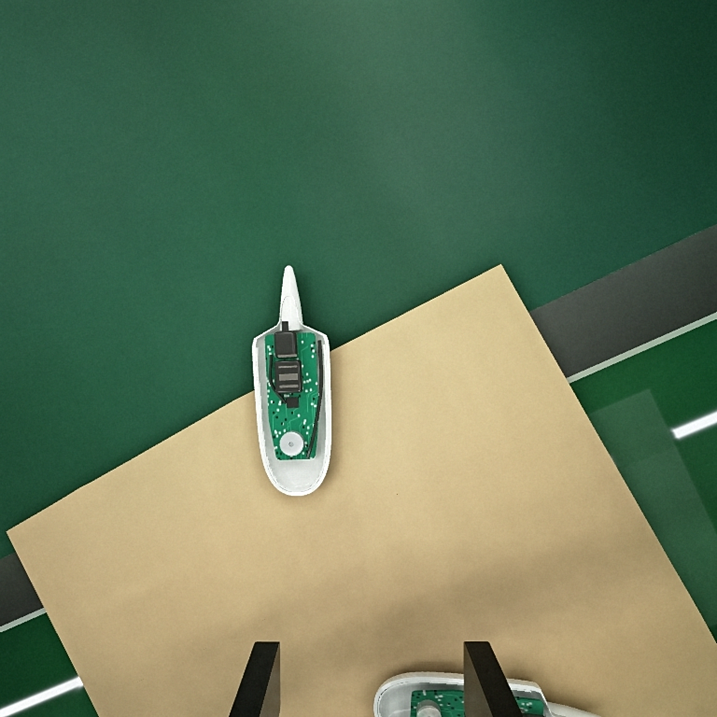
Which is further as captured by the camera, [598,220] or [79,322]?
[79,322]

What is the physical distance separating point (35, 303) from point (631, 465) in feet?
1.125

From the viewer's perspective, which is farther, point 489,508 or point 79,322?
point 79,322

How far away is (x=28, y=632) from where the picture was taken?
24.0cm

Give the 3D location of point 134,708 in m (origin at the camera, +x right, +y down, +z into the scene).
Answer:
(-0.122, 0.190, 0.213)

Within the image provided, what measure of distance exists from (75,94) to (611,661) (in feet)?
1.348

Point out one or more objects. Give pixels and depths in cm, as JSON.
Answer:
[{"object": "electronic assembly", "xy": [300, 415], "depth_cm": 19.2}]

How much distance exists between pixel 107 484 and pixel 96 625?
0.078 m

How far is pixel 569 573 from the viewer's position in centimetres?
19.6

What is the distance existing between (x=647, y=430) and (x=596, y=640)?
110 mm

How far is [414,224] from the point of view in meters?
0.205

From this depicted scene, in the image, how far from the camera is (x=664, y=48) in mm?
195

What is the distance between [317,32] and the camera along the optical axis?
207 millimetres

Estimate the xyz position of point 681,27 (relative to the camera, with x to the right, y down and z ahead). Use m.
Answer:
(0.161, -0.164, 0.194)

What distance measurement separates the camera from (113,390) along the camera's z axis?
219 mm

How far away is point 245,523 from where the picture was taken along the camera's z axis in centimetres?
20.7

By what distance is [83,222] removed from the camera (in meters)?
0.218
